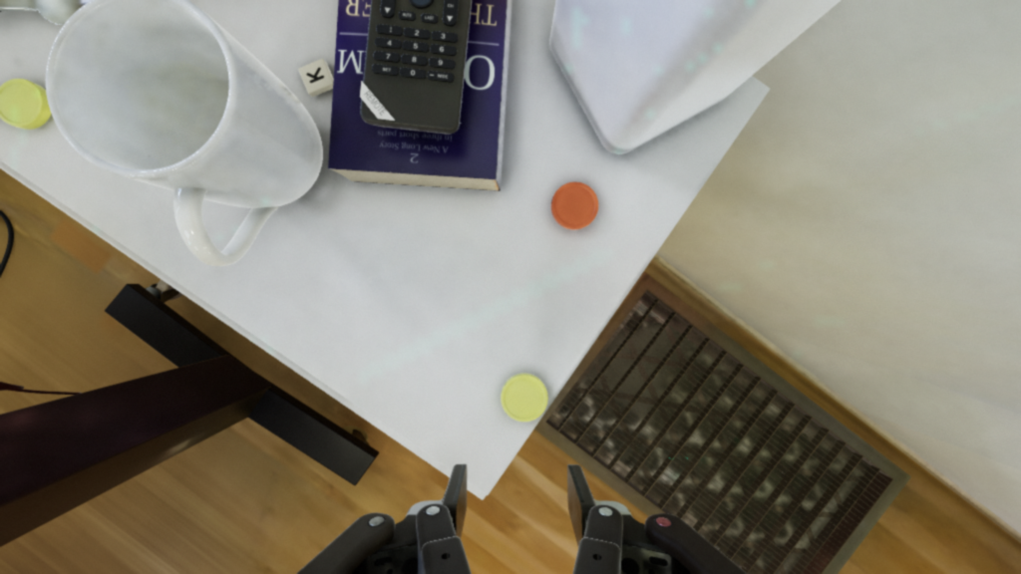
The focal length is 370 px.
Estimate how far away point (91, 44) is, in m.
0.168
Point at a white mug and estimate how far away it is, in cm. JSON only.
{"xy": [163, 132], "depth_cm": 21.0}
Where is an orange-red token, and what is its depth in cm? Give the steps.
Position in the image: (579, 213)
Edges: (557, 223), (592, 188)
Size in pixels = sqrt((592 - 557)**2 + (223 - 188)**2) = 49 px
Physical size ~ 3.4 cm
Distance from the camera = focal length * physical size / size in pixels = 370 * 3.4 / 49 = 25.7 cm
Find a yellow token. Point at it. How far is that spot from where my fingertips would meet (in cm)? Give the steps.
Where the fingertips would meet: at (517, 482), depth ~ 18.0 cm
Yellow token: at (525, 387), depth ~ 25.6 cm
Forward = object depth - fingertip depth = 25.6 - 18.0 = 7.6 cm
Right of the fingertips ~ 0.7 cm
Down from the fingertips ~ -2.6 cm
Total distance = sqrt(forward**2 + right**2 + down**2) = sqrt(7.6**2 + 0.7**2 + (-2.6)**2) = 8.1 cm
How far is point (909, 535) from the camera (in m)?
0.891
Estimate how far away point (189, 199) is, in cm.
17.7
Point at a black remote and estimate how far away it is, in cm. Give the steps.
Position in the image: (421, 69)
Edges: (366, 57), (465, 68)
Size in pixels = sqrt((465 - 366)**2 + (68 - 57)**2) = 100 px
Physical size ~ 5.5 cm
Distance from the camera = focal length * physical size / size in pixels = 370 * 5.5 / 100 = 20.4 cm
